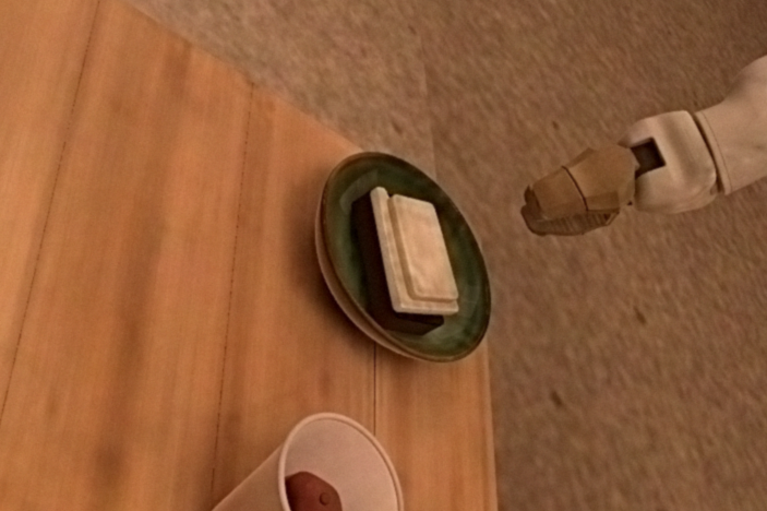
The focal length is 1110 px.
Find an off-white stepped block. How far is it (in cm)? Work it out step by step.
Pixel: (411, 226)
Edges: (404, 196), (427, 314)
Size in the image = sqrt((427 - 404)^2 + (314 - 196)^2) = 120 px
Real size ≈ 10.7 cm
Distance from the camera = focal length * real size / size in the image = 1110 * 10.7 / 120 = 99.0 cm
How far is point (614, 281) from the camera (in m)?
2.315
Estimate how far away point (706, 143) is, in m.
0.955
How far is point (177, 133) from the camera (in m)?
0.919
